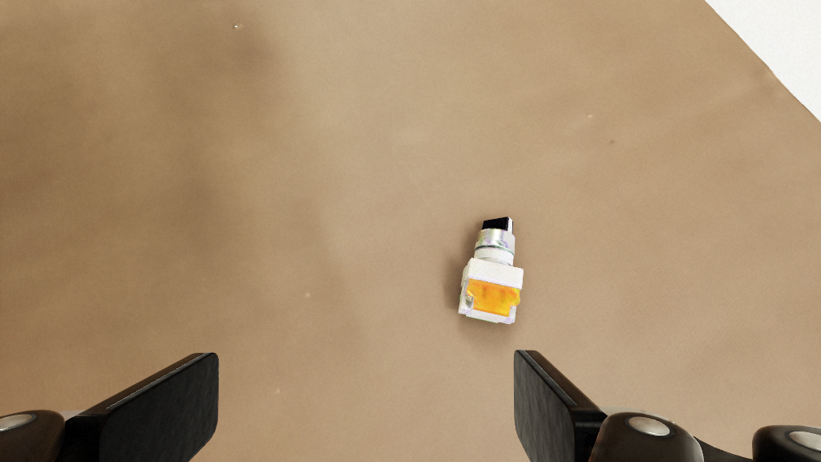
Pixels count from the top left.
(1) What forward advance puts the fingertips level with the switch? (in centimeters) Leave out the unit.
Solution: 13.8
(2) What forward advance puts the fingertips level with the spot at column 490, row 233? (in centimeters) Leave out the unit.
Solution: 14.9
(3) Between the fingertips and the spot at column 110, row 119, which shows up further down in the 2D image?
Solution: the fingertips
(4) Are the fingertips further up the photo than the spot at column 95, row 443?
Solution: yes
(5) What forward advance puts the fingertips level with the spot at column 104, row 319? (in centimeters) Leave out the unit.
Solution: 14.7
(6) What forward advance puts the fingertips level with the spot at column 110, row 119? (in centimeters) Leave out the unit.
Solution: 19.5
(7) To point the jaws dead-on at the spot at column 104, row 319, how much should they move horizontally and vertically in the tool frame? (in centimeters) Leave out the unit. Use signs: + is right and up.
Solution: -20.5, -1.5
